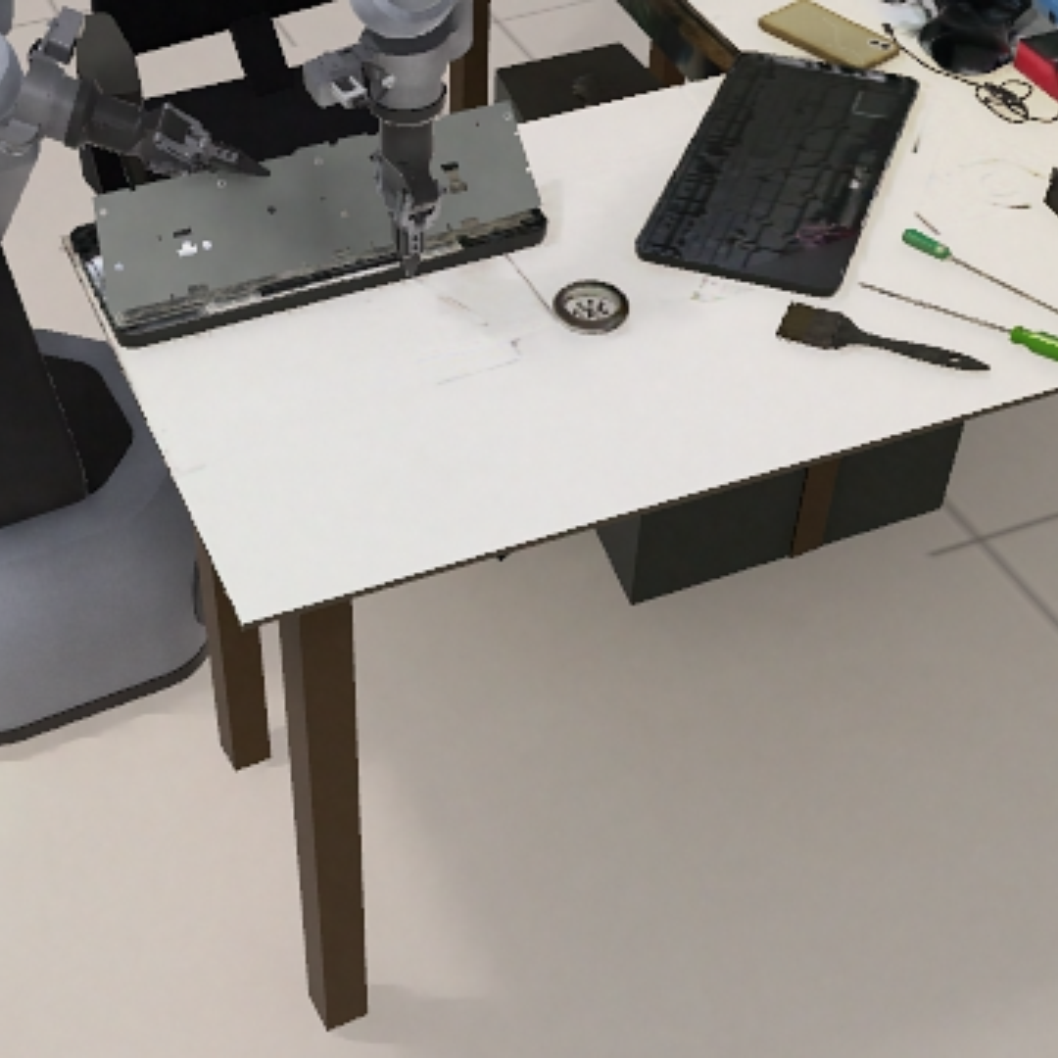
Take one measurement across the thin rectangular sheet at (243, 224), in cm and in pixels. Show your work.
Actual size ≈ 10.8 cm
Edge pixels: (232, 173), (256, 278)
Size in pixels = √((256 − 232)² + (278 − 173)²) = 108 px
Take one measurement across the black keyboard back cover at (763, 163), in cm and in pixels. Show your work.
Actual size ≈ 21.0 cm
Edge pixels: (693, 135), (872, 207)
Size in pixels = √((872 − 693)² + (207 − 135)²) = 193 px
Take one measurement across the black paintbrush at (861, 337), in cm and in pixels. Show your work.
Actual size ≈ 18.7 cm
Edge pixels: (782, 319), (990, 368)
Size in pixels = √((990 − 782)² + (368 − 319)²) = 214 px
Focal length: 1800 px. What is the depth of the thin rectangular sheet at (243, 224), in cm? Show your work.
Distance from the camera = focal length × actual size / size in pixels = 1800 × 10.8 / 108 = 180.0 cm
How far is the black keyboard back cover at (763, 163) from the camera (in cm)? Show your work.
Distance from the camera = focal length × actual size / size in pixels = 1800 × 21.0 / 193 = 195.9 cm
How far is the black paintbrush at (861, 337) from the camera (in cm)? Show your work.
Distance from the camera = focal length × actual size / size in pixels = 1800 × 18.7 / 214 = 157.3 cm
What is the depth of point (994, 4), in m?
2.03
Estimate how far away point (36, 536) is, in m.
2.17
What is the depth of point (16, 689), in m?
2.21
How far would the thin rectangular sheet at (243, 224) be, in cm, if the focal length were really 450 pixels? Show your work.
Distance from the camera = focal length × actual size / size in pixels = 450 × 10.8 / 108 = 45.0 cm
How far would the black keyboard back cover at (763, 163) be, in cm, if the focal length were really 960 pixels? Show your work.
Distance from the camera = focal length × actual size / size in pixels = 960 × 21.0 / 193 = 104.5 cm
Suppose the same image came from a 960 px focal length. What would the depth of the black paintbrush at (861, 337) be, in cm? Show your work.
Distance from the camera = focal length × actual size / size in pixels = 960 × 18.7 / 214 = 83.9 cm
